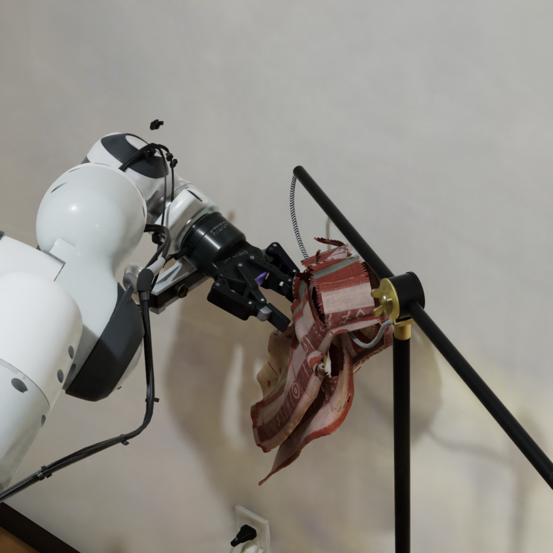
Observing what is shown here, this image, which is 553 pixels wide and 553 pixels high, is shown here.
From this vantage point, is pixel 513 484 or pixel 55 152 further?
pixel 55 152

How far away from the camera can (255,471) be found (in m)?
2.000

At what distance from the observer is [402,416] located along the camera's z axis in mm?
1338

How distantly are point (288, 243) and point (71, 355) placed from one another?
693mm

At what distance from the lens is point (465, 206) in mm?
1449

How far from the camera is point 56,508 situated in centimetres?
257.5

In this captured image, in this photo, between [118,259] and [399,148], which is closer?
[118,259]

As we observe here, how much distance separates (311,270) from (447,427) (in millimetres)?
331

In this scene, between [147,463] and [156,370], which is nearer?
[156,370]

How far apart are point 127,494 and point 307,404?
890 mm

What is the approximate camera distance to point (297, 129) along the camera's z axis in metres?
1.586

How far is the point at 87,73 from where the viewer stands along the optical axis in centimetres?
184.1

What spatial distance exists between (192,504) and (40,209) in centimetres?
111.9

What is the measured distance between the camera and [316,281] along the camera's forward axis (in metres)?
1.461

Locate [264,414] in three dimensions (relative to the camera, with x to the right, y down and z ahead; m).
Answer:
(-0.018, 0.197, 1.695)

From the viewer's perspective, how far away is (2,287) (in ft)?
3.341

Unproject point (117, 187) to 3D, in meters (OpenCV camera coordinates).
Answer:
(-0.161, -0.090, 1.196)
